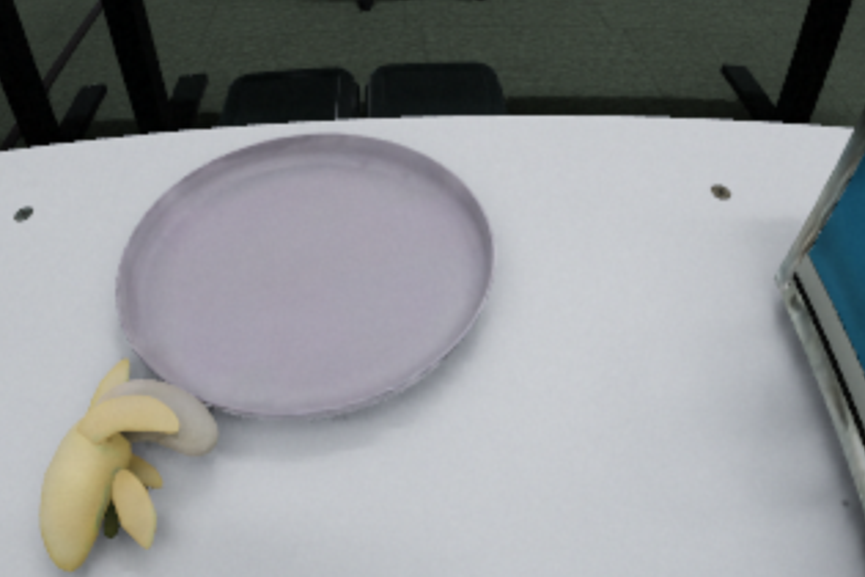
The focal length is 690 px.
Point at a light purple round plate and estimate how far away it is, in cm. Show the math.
Position in the image: (267, 245)
Endpoints: (118, 276), (494, 276)
Apparent span = 494 - 118 = 376 px
True span ≈ 27.0 cm
Distance from the camera = focal length * true span / apparent span = 690 * 27.0 / 376 = 49.5 cm
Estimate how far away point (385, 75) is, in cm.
145.3
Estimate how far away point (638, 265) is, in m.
0.49
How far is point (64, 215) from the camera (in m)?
0.54
